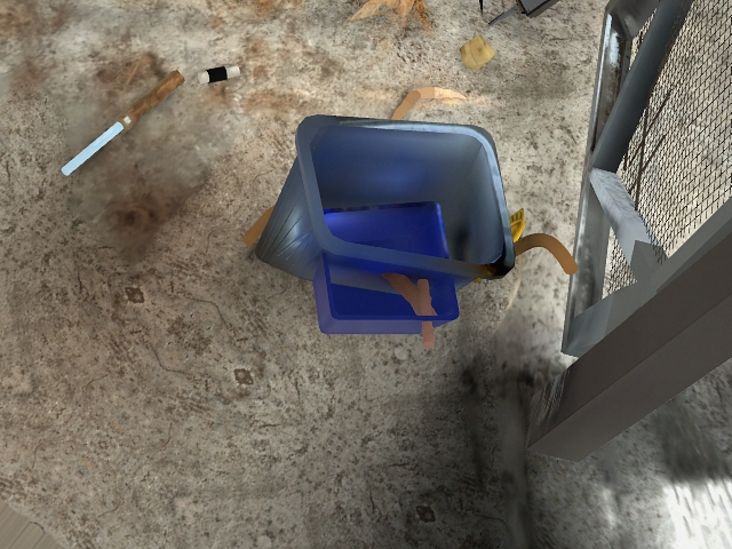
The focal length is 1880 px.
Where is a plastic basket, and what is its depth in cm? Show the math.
Location: (395, 164)
Edges: (278, 198), (508, 214)
Apparent size = √((508 − 278)² + (214 − 198)²) = 231 px
Real size ≈ 47.0 cm
Depth = focal length × real size / apparent size = 1880 × 47.0 / 231 = 382.5 cm
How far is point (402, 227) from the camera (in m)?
3.942
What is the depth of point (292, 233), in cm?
381.9
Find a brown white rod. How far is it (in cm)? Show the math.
Location: (135, 109)
Edges: (63, 173), (180, 74)
Apparent size = √((180 − 63)² + (173 − 74)²) = 153 px
Real size ≈ 33.7 cm
Depth = focal length × real size / apparent size = 1880 × 33.7 / 153 = 414.1 cm
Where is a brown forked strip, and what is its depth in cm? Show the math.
Location: (404, 287)
Edges: (405, 299), (426, 279)
Apparent size = √((426 − 405)² + (299 − 279)²) = 29 px
Real size ≈ 5.9 cm
Depth = focal length × real size / apparent size = 1880 × 5.9 / 29 = 382.5 cm
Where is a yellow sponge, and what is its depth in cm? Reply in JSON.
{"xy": [474, 56], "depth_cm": 418.6}
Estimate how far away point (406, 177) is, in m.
3.897
